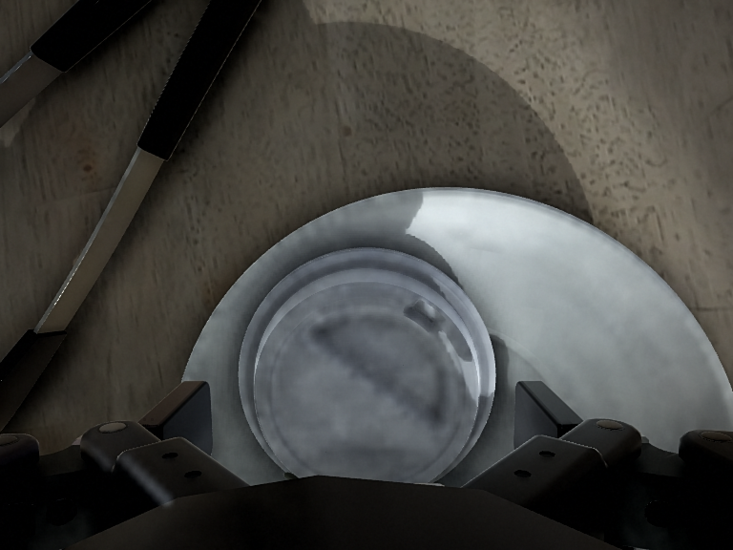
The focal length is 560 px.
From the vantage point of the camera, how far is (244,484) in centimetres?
7.9

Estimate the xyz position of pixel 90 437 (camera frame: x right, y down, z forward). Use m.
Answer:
(-0.053, 0.031, 0.107)

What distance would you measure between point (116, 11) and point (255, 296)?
0.119 meters

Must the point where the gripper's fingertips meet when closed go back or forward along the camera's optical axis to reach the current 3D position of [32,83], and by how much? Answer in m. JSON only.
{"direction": "forward", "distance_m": 0.041}

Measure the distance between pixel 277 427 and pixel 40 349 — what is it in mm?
98

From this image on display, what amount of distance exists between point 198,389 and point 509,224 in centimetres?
10.6

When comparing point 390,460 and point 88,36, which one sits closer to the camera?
point 390,460

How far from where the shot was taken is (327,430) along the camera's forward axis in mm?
171

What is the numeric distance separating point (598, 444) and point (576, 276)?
8.7 centimetres

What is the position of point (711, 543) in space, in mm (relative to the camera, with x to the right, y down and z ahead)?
(63, 49, 101)

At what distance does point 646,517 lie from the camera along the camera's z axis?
10.7 centimetres

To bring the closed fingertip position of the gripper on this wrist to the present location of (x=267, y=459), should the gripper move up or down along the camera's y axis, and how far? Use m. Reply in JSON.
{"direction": "down", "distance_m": 0.026}

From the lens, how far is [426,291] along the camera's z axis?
17.2cm

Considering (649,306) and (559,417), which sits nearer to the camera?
(559,417)

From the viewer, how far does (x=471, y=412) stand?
16.9cm

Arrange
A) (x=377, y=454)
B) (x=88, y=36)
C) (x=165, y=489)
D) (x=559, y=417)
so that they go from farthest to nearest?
(x=88, y=36) > (x=377, y=454) > (x=559, y=417) > (x=165, y=489)

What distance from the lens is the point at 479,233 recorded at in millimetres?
182

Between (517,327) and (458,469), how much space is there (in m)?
0.053

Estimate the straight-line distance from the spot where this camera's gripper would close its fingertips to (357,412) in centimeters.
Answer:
0.4

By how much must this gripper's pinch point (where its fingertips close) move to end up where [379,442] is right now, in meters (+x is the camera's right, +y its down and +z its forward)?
(0.004, 0.012, 0.001)

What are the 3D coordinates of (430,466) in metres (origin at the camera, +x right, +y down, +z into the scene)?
(0.020, 0.059, 0.171)

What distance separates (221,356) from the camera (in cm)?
19.1

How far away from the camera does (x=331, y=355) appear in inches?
6.64

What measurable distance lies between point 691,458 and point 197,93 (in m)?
0.185

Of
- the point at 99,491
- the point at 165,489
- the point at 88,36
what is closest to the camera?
the point at 165,489

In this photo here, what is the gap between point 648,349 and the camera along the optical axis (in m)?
0.176

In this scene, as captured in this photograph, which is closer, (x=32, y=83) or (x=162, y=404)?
(x=162, y=404)
